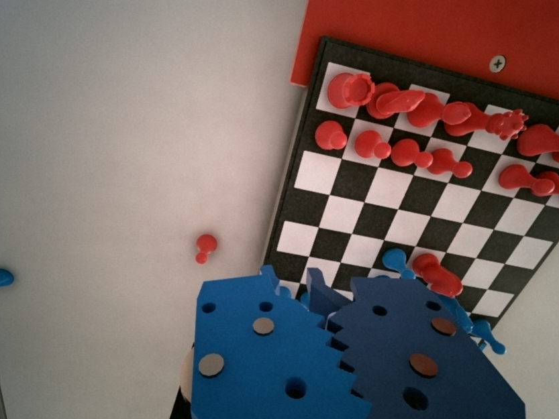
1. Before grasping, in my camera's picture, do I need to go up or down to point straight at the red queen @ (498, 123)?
Up.
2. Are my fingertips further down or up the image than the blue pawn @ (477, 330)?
Up.
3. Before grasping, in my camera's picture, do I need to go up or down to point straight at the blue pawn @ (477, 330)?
Down.
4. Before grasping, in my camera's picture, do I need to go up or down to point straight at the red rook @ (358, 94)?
Up.
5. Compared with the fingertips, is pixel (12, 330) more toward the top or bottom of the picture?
Bottom.
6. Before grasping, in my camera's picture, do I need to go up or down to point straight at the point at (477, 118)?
Up.
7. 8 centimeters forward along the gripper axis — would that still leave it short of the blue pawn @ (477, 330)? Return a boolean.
False
